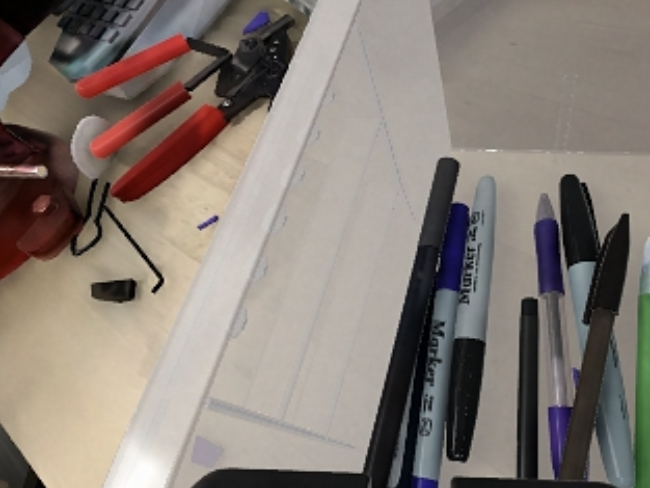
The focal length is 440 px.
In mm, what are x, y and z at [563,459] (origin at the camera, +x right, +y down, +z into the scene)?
(85, 76, 134)

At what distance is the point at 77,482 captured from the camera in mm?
227

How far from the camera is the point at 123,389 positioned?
0.247m

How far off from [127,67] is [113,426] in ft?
0.803

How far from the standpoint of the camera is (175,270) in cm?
27.8

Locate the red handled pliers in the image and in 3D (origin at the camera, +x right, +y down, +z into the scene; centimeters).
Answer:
(223,117), at (-6.3, -8.2, 32.5)

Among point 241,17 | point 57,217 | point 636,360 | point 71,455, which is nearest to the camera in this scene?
point 636,360

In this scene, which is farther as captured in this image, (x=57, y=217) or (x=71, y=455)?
(x=57, y=217)

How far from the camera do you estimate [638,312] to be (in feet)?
0.519

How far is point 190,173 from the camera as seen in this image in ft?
1.047

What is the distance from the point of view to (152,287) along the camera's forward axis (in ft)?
0.910

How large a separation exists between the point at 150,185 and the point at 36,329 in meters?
0.113

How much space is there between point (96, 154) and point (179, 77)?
0.097 metres

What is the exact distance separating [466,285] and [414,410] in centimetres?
5.8

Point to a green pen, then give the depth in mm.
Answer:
(644, 428), 135 mm

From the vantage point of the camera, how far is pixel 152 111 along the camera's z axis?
1.063 ft

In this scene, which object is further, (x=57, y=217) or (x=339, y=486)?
(x=57, y=217)

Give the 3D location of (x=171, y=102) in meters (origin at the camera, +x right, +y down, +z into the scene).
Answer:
(-0.096, -0.089, 0.324)

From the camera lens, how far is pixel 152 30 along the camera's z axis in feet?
1.239

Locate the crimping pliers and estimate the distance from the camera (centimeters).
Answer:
(156, 57), 35.1 centimeters
